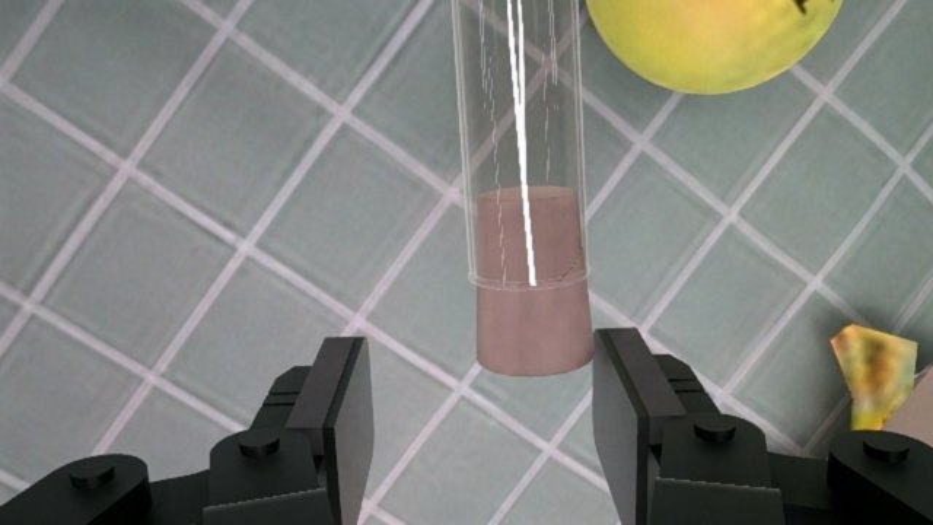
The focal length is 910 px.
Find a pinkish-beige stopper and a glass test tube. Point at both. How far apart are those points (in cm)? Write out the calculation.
Pinkish-beige stopper: pixel (535, 330), depth ≈ 13.8 cm
Glass test tube: pixel (531, 140), depth ≈ 13.2 cm
Difference across the image ≈ 2.8 cm
Depth difference = 13.8 − 13.2 = 0.6 cm
Total distance = √(difference across the image² + depth difference²) = √(2.8² + 0.6²) = 2.9 cm
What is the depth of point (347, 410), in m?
0.130
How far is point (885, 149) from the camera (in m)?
0.292
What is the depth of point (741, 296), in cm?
29.4
